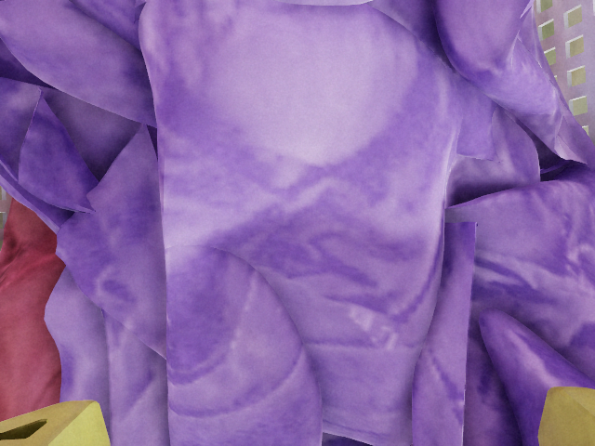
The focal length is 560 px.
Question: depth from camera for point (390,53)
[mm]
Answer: 124

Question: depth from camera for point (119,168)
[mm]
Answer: 157

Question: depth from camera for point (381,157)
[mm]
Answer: 124

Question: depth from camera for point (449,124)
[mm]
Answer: 135

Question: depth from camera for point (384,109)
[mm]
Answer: 123

